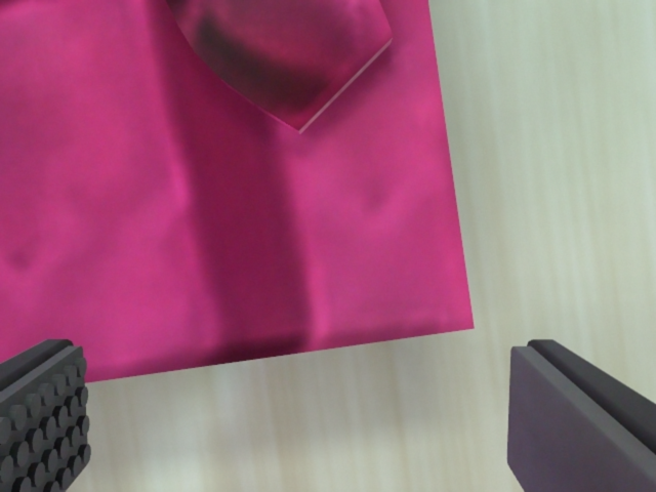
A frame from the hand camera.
Q: Depth to point column 45, row 285, please. Give it in m.
A: 0.152 meters
Q: What's the camera's distance to point column 191, row 209? Give it in m.
A: 0.150 meters
Q: Tell me the distance between point column 630, row 475 and point column 191, row 209. Give it in m.
A: 0.113 meters
Q: Along the viewing direction, how far away is point column 82, row 215? Give it in m.
A: 0.151 meters
